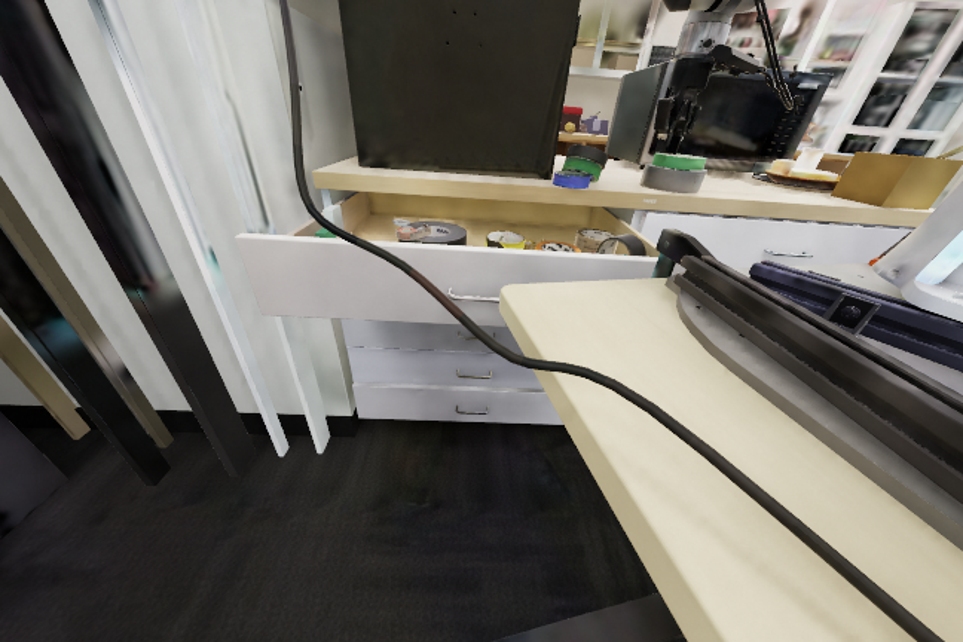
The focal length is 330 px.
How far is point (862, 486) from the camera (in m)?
0.138
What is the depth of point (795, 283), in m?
0.257
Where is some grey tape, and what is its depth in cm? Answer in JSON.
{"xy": [654, 173], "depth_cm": 79.8}
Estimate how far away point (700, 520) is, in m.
0.122
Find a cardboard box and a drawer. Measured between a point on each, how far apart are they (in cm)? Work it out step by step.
Cardboard box: pixel (907, 189), depth ≈ 77.9 cm
Drawer: pixel (516, 399), depth ≈ 107.4 cm
Difference across the image ≈ 105.8 cm
Depth difference = 107.4 - 77.9 = 29.5 cm
Distance = √(difference across the image² + depth difference²) = √(105.8² + 29.5²) = 109.8 cm
